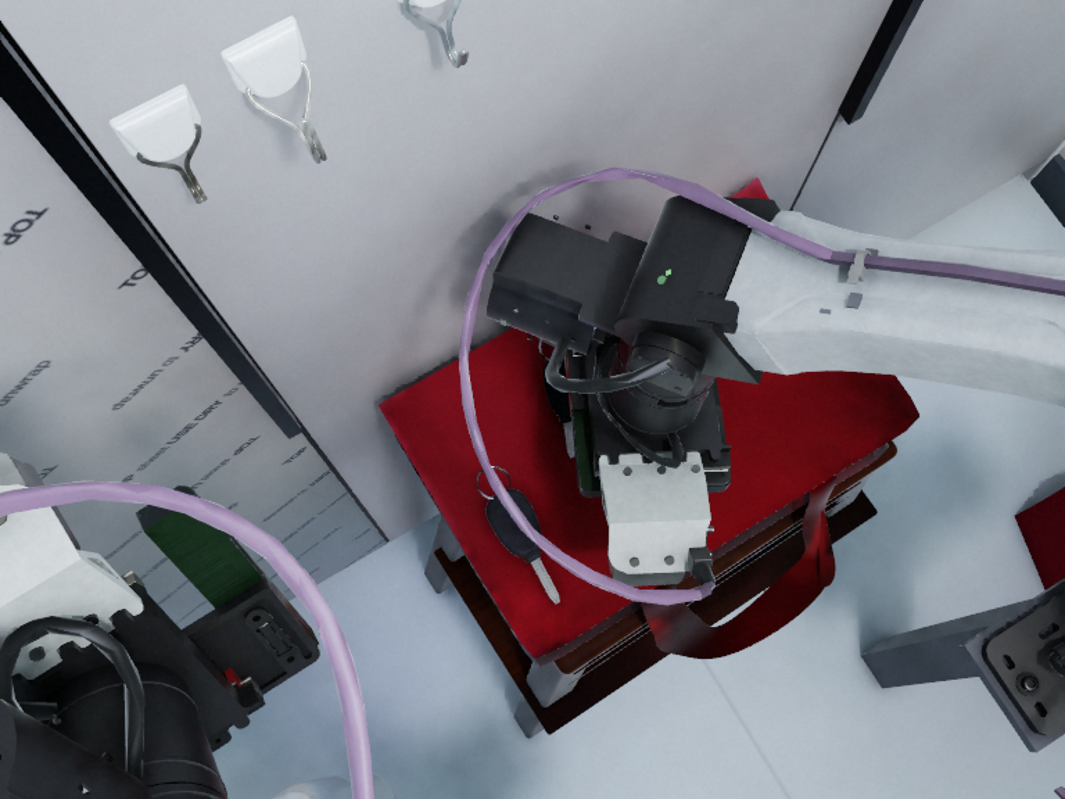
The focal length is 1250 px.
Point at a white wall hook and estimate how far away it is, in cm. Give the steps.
Location: (268, 63)
Edges: (255, 33), (320, 162)
Span in the image = √((320 − 255)² + (162 − 33)²) = 144 px
True span ≈ 4.9 cm
Depth = focal length × true span / span in the image = 1250 × 4.9 / 144 = 42.5 cm
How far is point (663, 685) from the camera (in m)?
1.391
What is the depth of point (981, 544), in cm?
143.1
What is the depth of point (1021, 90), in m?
1.114
